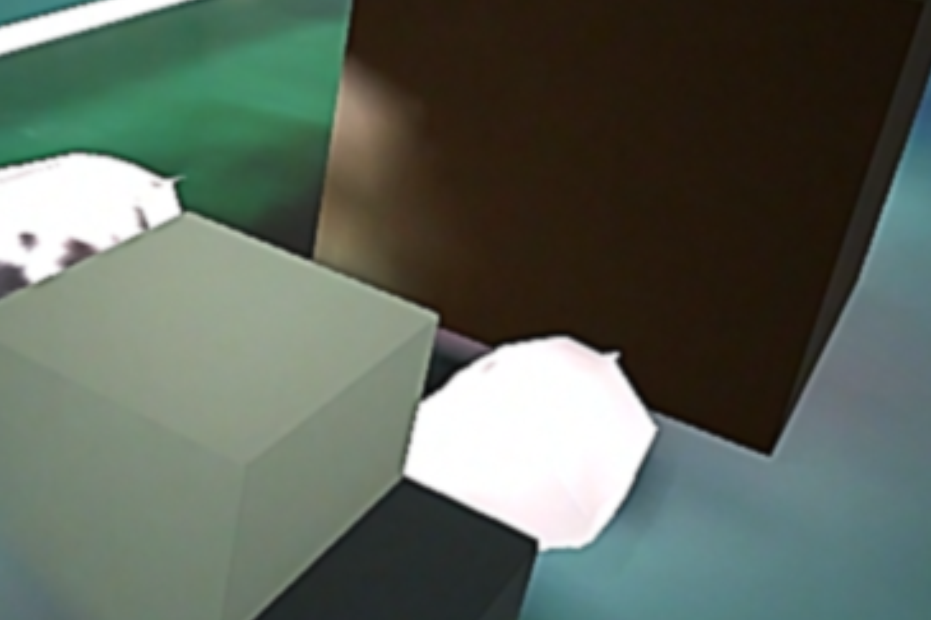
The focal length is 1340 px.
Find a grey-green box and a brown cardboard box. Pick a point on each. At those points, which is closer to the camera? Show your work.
Grey-green box: at (238, 468), depth ≈ 39.2 cm
Brown cardboard box: at (633, 174), depth ≈ 73.2 cm
Compare the depths: 39.2 < 73.2
Closer to the camera: grey-green box
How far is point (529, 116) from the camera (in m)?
0.75
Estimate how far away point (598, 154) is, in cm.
73.9
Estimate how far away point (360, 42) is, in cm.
79.3
